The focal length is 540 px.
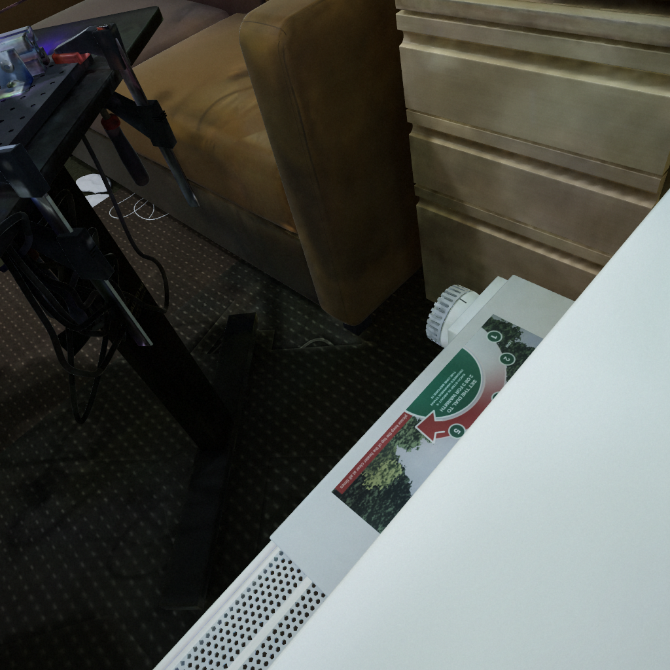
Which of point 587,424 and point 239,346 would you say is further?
point 239,346

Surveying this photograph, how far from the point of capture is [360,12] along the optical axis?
2.616 feet

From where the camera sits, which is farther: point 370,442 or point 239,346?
point 239,346

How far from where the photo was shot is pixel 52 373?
1375 mm

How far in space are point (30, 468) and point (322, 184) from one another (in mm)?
909

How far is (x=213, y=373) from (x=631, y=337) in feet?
3.678

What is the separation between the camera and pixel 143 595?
965 mm

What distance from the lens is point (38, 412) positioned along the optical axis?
1298mm

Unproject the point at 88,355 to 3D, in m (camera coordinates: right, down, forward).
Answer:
(-0.639, 0.053, 1.389)

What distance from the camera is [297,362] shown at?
1233 millimetres

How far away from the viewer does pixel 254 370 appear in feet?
4.078

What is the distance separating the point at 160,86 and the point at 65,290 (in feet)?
2.864

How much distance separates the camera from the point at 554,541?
7.05 inches

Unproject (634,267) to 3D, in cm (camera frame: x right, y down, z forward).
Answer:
(13.7, -3.1, 24.5)

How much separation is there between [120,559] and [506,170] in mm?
965

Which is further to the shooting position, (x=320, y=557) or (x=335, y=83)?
(x=335, y=83)

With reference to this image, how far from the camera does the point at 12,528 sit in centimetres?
110.7
